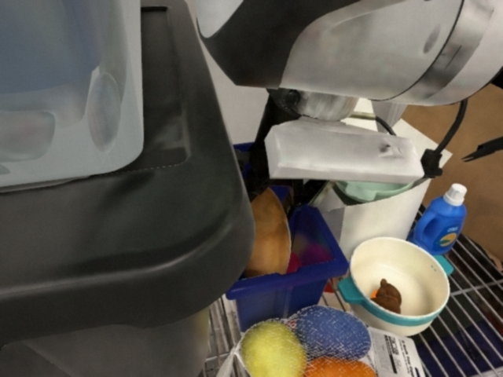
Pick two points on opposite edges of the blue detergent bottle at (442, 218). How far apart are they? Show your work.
Actual span ~ 6.0 cm
Edges: (426, 207), (460, 230)
Span in pixels = sqrt((460 - 426)**2 + (230 - 207)**2) = 41 px
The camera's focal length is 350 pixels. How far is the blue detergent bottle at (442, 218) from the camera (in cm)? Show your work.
Depth = focal length * actual span / span in pixels = 350 * 6.0 / 41 = 51.2 cm
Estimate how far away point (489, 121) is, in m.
0.540
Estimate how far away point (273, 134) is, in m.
0.265
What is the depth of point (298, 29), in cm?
13.4
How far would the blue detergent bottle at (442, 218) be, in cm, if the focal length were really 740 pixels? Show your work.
Depth = focal length * actual span / span in pixels = 740 * 6.0 / 41 = 108.3 cm
